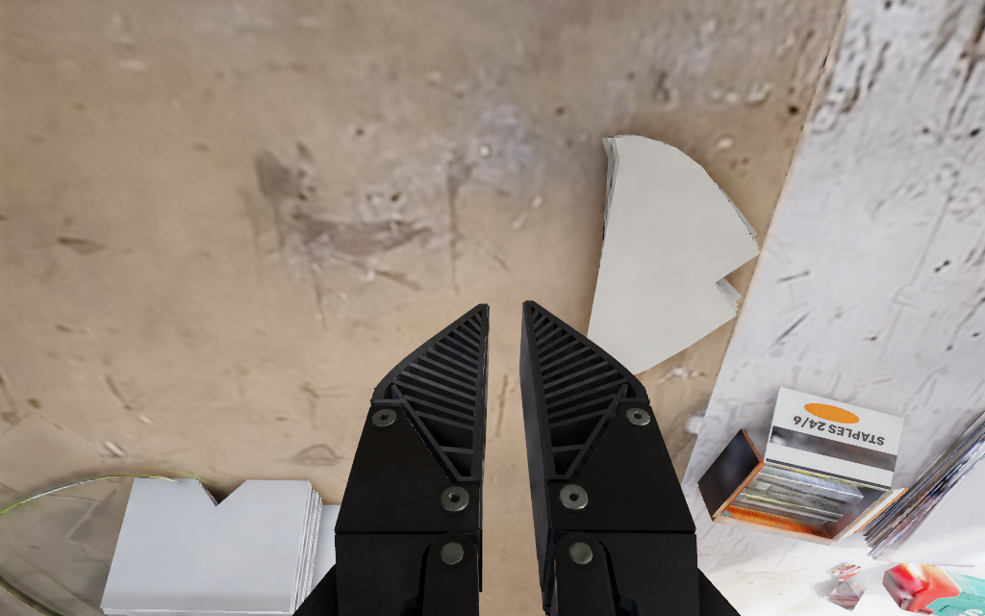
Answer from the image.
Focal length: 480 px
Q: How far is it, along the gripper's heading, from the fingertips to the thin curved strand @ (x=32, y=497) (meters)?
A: 0.049
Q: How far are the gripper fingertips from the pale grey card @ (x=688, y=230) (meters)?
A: 0.080
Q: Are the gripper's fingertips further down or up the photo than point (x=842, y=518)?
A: Up.
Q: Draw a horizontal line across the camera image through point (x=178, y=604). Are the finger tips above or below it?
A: Above.
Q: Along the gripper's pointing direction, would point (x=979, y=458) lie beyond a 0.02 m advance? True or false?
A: True.
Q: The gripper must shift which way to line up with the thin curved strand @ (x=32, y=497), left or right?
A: left
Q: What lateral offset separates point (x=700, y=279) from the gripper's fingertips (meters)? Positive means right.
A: 0.075
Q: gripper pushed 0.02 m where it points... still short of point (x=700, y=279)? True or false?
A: True.
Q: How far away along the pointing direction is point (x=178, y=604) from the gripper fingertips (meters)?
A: 0.005
